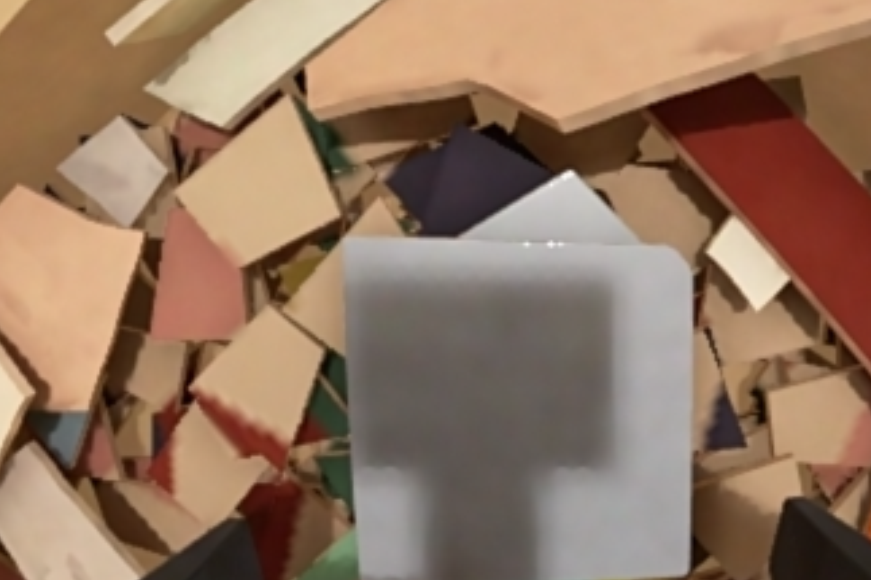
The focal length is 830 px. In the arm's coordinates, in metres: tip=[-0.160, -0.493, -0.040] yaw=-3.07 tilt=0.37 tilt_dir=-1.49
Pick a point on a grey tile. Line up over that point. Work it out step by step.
Grey tile: pixel (489, 379)
Spot straight below the gripper: (515, 464)
Offset right in the picture ≈ -0.004 m
Offset up in the picture ≈ 0.016 m
Picture right, in the arm's axes = (cos(yaw), sin(yaw)) = (cos(-3.07), sin(-3.07)) = (-0.997, -0.072)
Picture up, in the arm's axes = (-sin(yaw), cos(yaw)) = (0.072, -0.997)
Move = offset right · picture right + offset up · picture up = -0.004 · (-0.997, -0.072) + 0.016 · (0.072, -0.997) = (0.005, -0.016) m
Target = tip + move = (-0.160, -0.493) + (0.005, -0.016) = (-0.155, -0.509) m
Length of the move = √(0.005² + (-0.016)²) = 0.017 m
Lined up already (within 0.02 m)? 0.017 < 0.02, so yes
